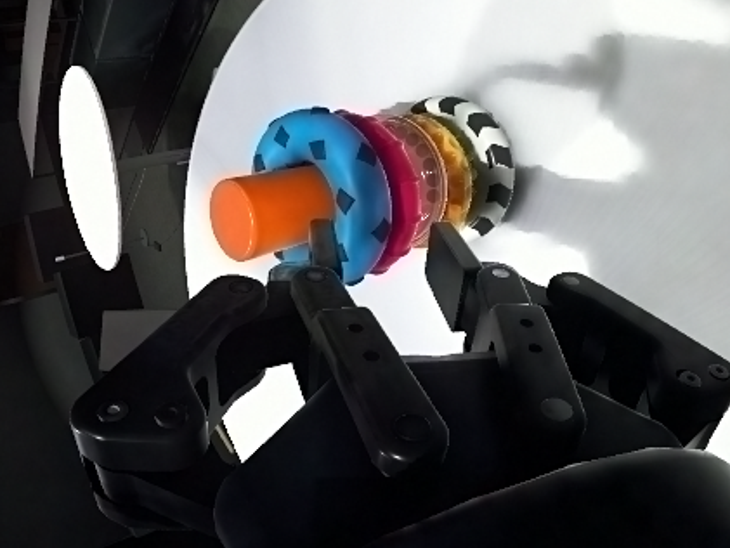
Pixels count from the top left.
From the camera's point of view, which is nearer: the blue ring at (290, 137) or the point at (283, 434)? Format: JSON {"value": "point at (283, 434)"}
From the camera's point of view, which is nearer: the point at (703, 184) or the point at (307, 91)? Format: JSON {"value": "point at (703, 184)"}
From the camera's point of view, which is nearer: the point at (224, 347) or the point at (590, 156)? Format: JSON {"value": "point at (224, 347)"}
From the camera's point of view, which is nearer: the point at (262, 347) or the point at (413, 313)? Format: JSON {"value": "point at (262, 347)"}
Judging from the image, how far is the blue ring at (290, 137) from the point at (224, 347)? I need it in centimetres. Format: JSON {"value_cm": 15.4}
What is the direct line distance between the point at (262, 347) and the point at (283, 434)? I need it in centimetres. Format: JSON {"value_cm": 4.1}
